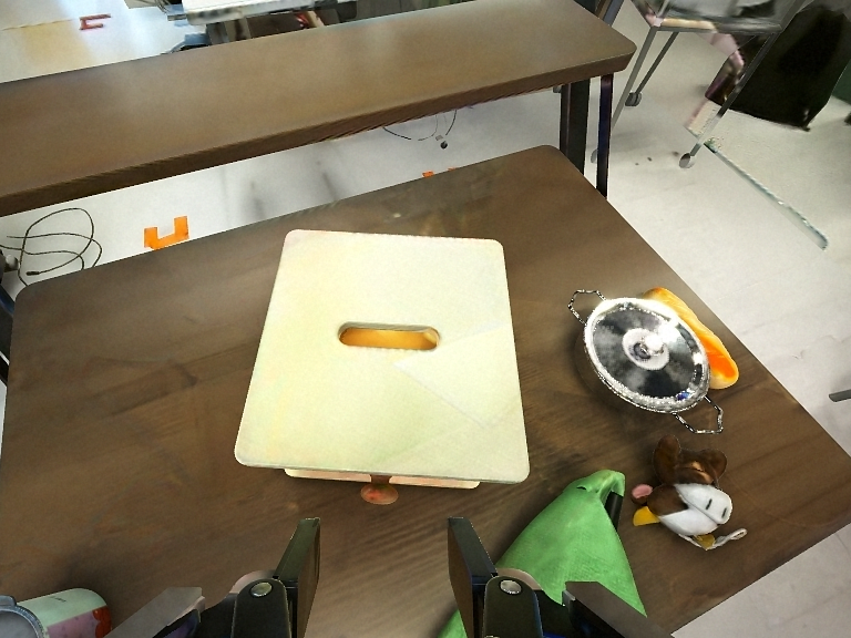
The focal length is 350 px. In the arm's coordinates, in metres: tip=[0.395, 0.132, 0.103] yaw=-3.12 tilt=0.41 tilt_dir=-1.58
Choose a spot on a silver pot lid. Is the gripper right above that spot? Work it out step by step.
Silver pot lid: pixel (663, 366)
Spot straight below the gripper: (381, 524)
Error right in the image ≈ 0.225 m
Error up in the image ≈ 0.112 m
Image right, in the arm's axes = (cos(yaw), sin(yaw)) = (cos(-3.12), sin(-3.12)) = (-1.000, -0.022)
Image up, in the arm's axes = (-sin(yaw), cos(yaw)) = (0.022, -1.000)
Move = error right × image right + error up × image up = 0.225 × (-1.000, -0.022) + 0.112 × (0.022, -1.000) = (-0.223, -0.117) m
New position = tip + move = (0.395, 0.132) + (-0.223, -0.117) = (0.172, 0.015) m
Length of the move = √((-0.223)² + (-0.117)²) = 0.252 m
Lined up (within 0.02 m)? 0.252 ≥ 0.02, so no
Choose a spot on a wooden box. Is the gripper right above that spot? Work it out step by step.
Wooden box: pixel (390, 286)
Spot straight below the gripper: (381, 524)
Error right in the image ≈ 0.004 m
Error up in the image ≈ 0.135 m
Image right, in the arm's axes = (cos(yaw), sin(yaw)) = (cos(-3.12), sin(-3.12)) = (-1.000, -0.022)
Image up, in the arm's axes = (-sin(yaw), cos(yaw)) = (0.022, -1.000)
Move = error right × image right + error up × image up = 0.004 × (-1.000, -0.022) + 0.135 × (0.022, -1.000) = (-0.001, -0.135) m
New position = tip + move = (0.395, 0.132) + (-0.001, -0.135) = (0.394, -0.003) m
Length of the move = √((-0.001)² + (-0.135)²) = 0.135 m
Lined up (within 0.02 m)? 0.135 ≥ 0.02, so no
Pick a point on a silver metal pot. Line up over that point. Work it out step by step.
Silver metal pot: pixel (617, 399)
Spot straight below the gripper: (381, 524)
Error right in the image ≈ 0.190 m
Error up in the image ≈ 0.089 m
Image right, in the arm's axes = (cos(yaw), sin(yaw)) = (cos(-3.12), sin(-3.12)) = (-1.000, -0.022)
Image up, in the arm's axes = (-sin(yaw), cos(yaw)) = (0.022, -1.000)
Move = error right × image right + error up × image up = 0.190 × (-1.000, -0.022) + 0.089 × (0.022, -1.000) = (-0.188, -0.093) m
New position = tip + move = (0.395, 0.132) + (-0.188, -0.093) = (0.207, 0.039) m
Length of the move = √((-0.188)² + (-0.093)²) = 0.210 m
Lined up before the move (within 0.02 m)? 0.210 ≥ 0.02, so no
